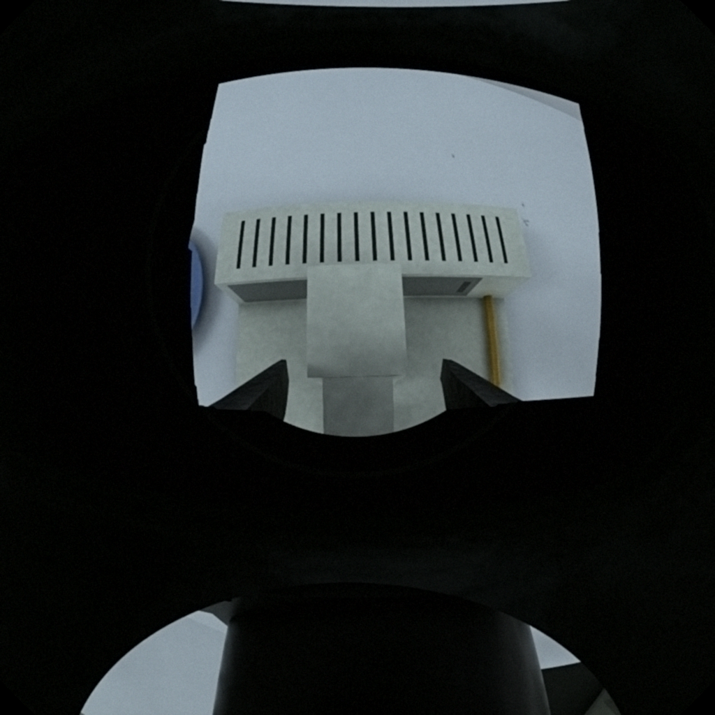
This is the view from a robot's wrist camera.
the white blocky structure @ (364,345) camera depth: 0.133 meters.
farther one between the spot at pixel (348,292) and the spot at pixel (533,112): The spot at pixel (533,112).
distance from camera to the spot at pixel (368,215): 0.223 meters.
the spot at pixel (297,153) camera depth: 0.343 meters.
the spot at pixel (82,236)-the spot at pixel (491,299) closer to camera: The spot at pixel (82,236).
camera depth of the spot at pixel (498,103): 0.360 meters.
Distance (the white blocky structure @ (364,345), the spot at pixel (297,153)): 0.328 meters.
